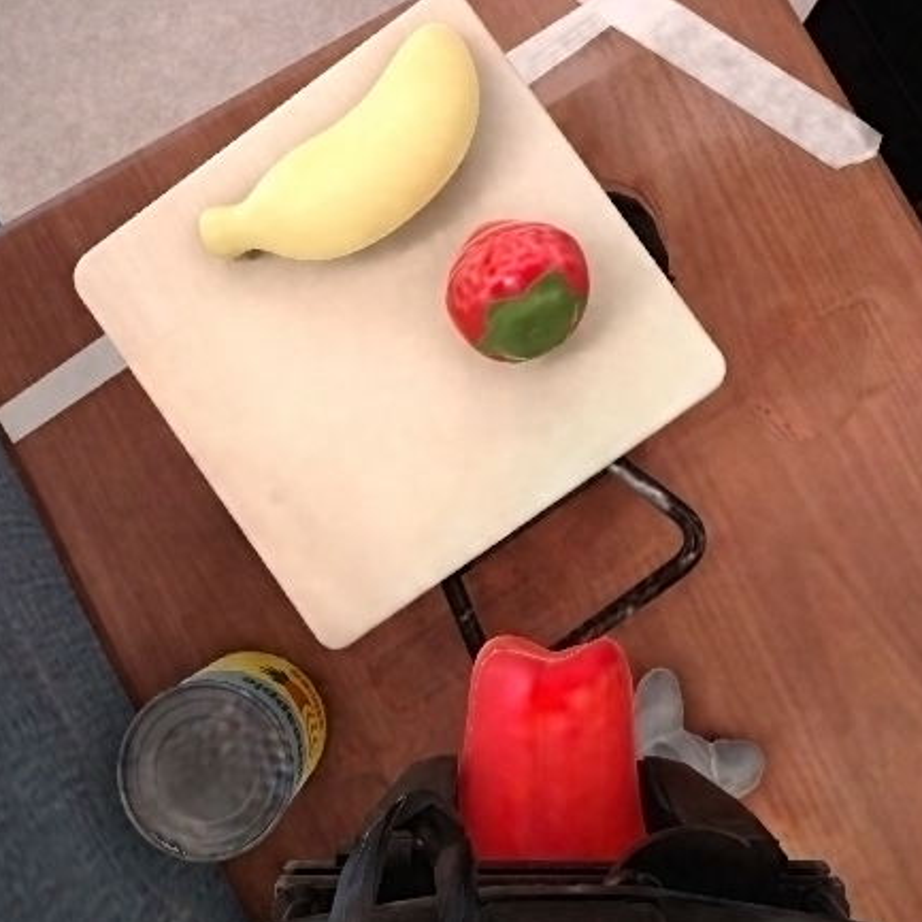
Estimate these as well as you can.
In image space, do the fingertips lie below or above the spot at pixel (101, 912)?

Above

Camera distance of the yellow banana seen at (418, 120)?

8.7 inches

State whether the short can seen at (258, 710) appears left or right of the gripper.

Left

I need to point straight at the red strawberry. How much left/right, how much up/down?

Left 0.3 inches / up 4.8 inches

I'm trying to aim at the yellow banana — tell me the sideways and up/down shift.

Left 1.3 inches / up 6.8 inches

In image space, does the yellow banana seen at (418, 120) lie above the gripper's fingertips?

Yes

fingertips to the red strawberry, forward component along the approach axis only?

0.6 inches

